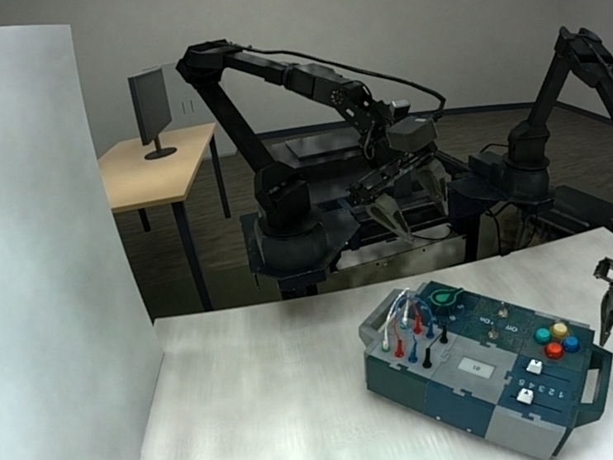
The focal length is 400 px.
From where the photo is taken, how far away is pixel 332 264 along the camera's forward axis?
988 mm

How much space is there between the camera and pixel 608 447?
397 millimetres

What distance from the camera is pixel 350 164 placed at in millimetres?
1354

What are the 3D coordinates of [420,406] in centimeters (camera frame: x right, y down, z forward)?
(16.4, 26.1, 52.5)

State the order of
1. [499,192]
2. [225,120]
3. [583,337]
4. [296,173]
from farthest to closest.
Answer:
[499,192] > [296,173] > [225,120] > [583,337]

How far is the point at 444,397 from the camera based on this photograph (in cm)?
48.2

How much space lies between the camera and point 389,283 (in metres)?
0.848

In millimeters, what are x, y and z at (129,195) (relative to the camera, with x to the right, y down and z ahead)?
(-767, -143, 1592)

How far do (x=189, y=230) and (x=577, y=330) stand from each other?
145.3 centimetres

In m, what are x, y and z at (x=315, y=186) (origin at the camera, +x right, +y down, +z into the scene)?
(0.027, -0.136, 1.222)

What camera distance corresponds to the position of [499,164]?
34.22 inches

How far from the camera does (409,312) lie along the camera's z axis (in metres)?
0.629

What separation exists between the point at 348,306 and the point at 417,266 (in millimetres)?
346

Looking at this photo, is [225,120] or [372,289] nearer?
[225,120]

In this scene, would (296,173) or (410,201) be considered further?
(410,201)

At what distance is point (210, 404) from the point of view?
61.2cm

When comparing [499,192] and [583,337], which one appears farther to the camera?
[499,192]

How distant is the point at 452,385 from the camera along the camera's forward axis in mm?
483

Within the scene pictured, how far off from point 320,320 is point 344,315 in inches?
1.95

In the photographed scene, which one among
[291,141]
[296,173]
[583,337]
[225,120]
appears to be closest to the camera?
[583,337]

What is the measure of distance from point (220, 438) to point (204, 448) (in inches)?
1.18

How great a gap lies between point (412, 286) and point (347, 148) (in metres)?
0.595

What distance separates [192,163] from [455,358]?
1645 millimetres
